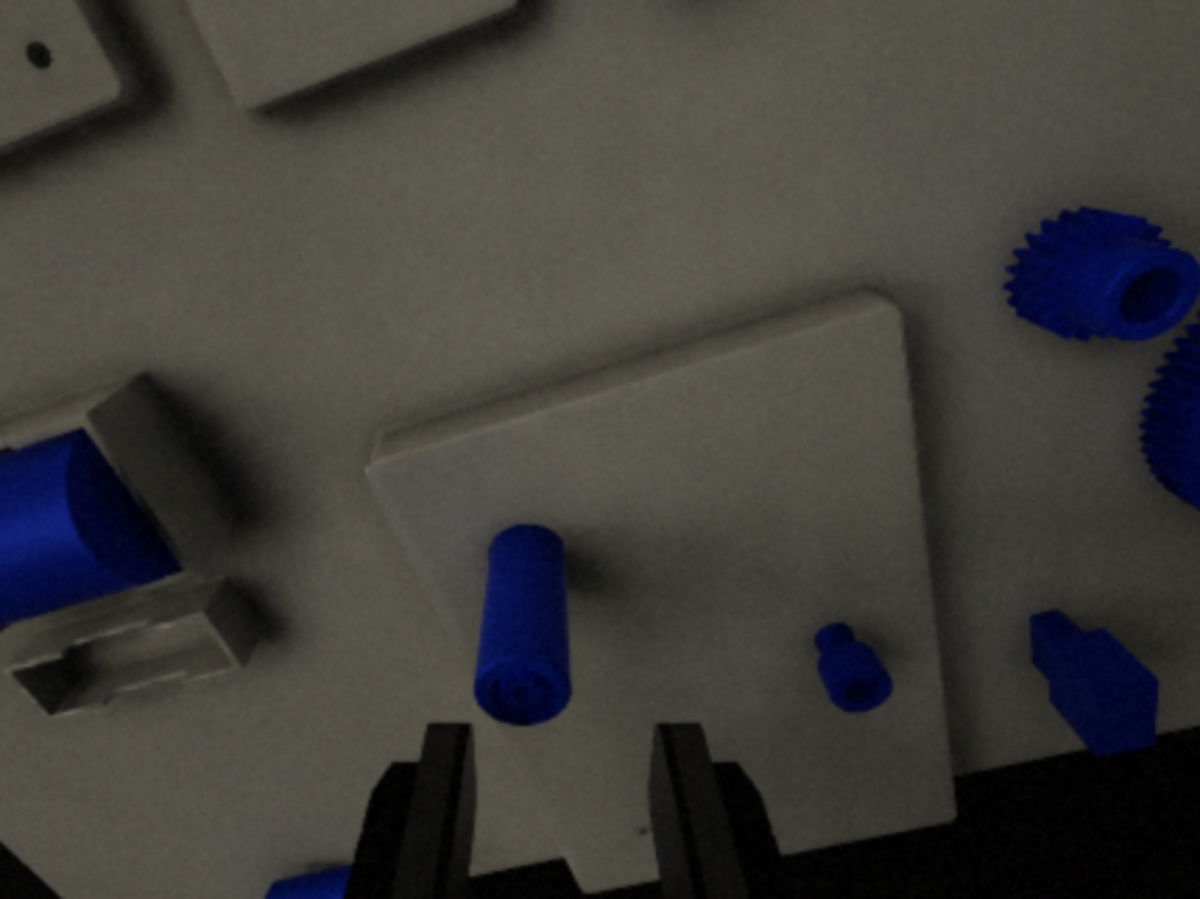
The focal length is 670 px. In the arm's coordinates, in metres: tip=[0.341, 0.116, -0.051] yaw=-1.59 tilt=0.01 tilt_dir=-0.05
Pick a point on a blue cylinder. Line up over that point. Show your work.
Blue cylinder: pixel (537, 660)
Going straight down, the gripper lands at: (558, 596)
Offset right in the image: about -0.003 m
Offset up in the image: about 0.017 m (measured in the arm's xy plane; from this camera angle, the point appears below the landing spot)
Image right, in the arm's axes = (cos(yaw), sin(yaw)) = (cos(-1.59), sin(-1.59)) = (-0.019, -1.000)
Image up, in the arm's axes = (-sin(yaw), cos(yaw)) = (1.000, -0.019)
Move = offset right * image right + offset up * image up = -0.003 * (-0.019, -1.000) + 0.017 * (1.000, -0.019) = (0.017, 0.003) m
New position = tip + move = (0.341, 0.116) + (0.017, 0.003) = (0.358, 0.119) m
Distance to move = sqrt(0.017^2 + 0.003^2) = 0.017 m
Lined up already (within 0.02 m)? 0.017 < 0.02, so yes
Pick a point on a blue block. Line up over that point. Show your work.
Blue block: pixel (1089, 696)
Going straight down, the gripper lands at: (558, 596)
Offset right in the image: about 0.116 m
Offset up in the image: about -0.020 m
Image right, in the arm's axes = (cos(yaw), sin(yaw)) = (cos(-1.59), sin(-1.59)) = (-0.019, -1.000)
Image up, in the arm's axes = (-sin(yaw), cos(yaw)) = (1.000, -0.019)
Move = offset right * image right + offset up * image up = 0.116 * (-0.019, -1.000) + (-0.020) * (1.000, -0.019) = (-0.022, -0.116) m
New position = tip + move = (0.341, 0.116) + (-0.022, -0.116) = (0.319, 0.000) m
Distance to move = sqrt((-0.022)^2 + (-0.116)^2) = 0.118 m
Lined up already (within 0.02 m)? 0.118 >= 0.02, so no
